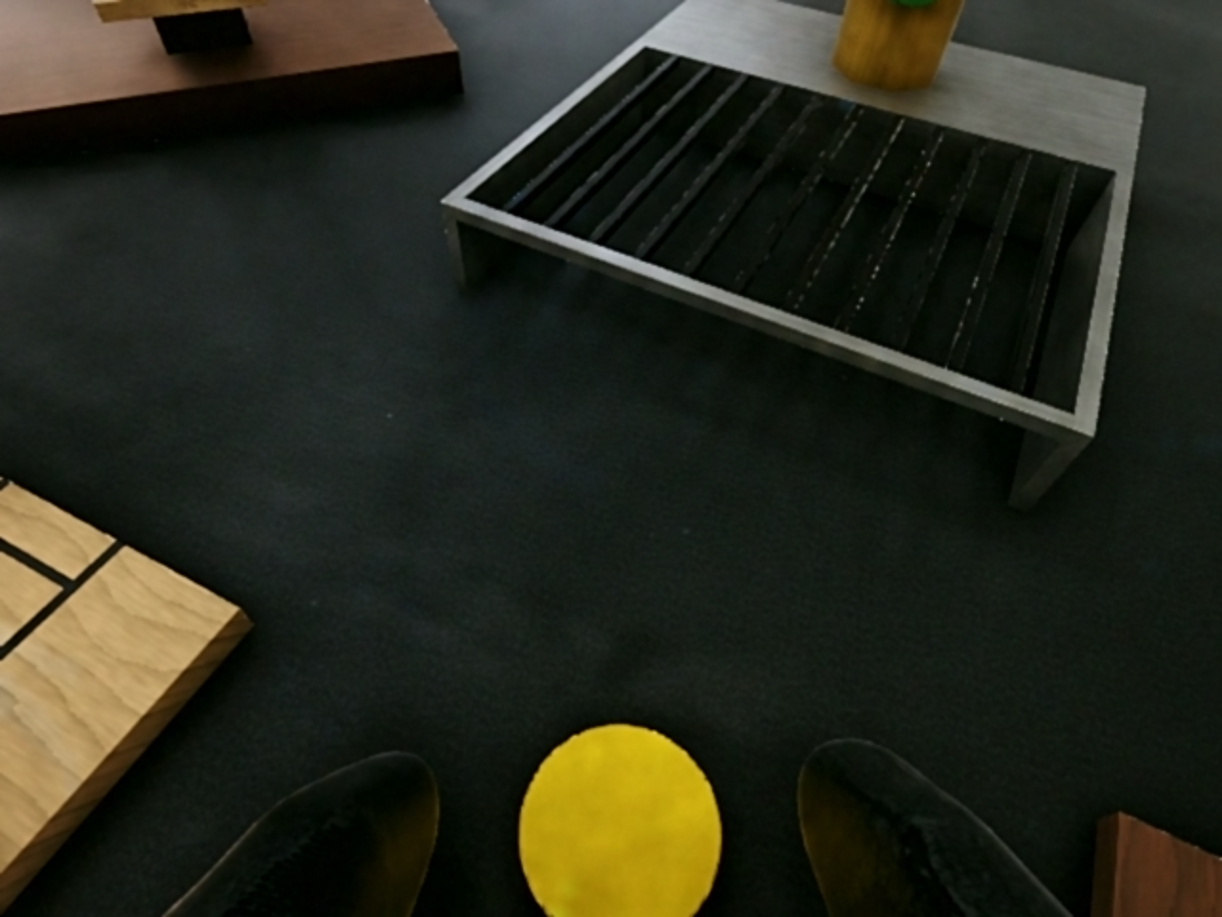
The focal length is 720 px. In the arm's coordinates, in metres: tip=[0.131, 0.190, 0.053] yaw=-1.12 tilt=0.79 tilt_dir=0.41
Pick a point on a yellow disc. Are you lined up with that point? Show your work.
Yellow disc: at (587, 812)
Where the gripper would land if it went straight down: (612, 812)
Error right in the picture ≈ -0.004 m
Error up in the picture ≈ 0.000 m
Picture right, in the arm's axes = (cos(yaw), sin(yaw)) = (cos(-1.12), sin(-1.12)) = (0.436, -0.900)
Picture up, in the arm's axes = (-sin(yaw), cos(yaw)) = (0.900, 0.436)
Move = error right × picture right + error up × picture up = -0.004 × (0.436, -0.900) + 0.000 × (0.900, 0.436) = (-0.002, 0.004) m
New position = tip + move = (0.131, 0.190) + (-0.002, 0.004) = (0.129, 0.194) m
Distance to move = √((-0.002)² + 0.004²) = 0.004 m
Lined up (within 0.02 m)? 0.004 < 0.02, so yes
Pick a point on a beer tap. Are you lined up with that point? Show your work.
Beer tap: at (755, 79)
Where the gripper would land if it went straight down: (612, 812)
Error right in the picture ≈ 0.043 m
Error up in the picture ≈ 0.196 m
Picture right, in the arm's axes = (cos(yaw), sin(yaw)) = (cos(-1.12), sin(-1.12)) = (0.436, -0.900)
Picture up, in the arm's axes = (-sin(yaw), cos(yaw)) = (0.900, 0.436)
Move = error right × picture right + error up × picture up = 0.043 × (0.436, -0.900) + 0.196 × (0.900, 0.436) = (0.195, 0.047) m
New position = tip + move = (0.131, 0.190) + (0.195, 0.047) = (0.326, 0.237) m
Distance to move = √(0.195² + 0.047²) = 0.201 m
Lined up (within 0.02 m)? 0.201 ≥ 0.02, so no
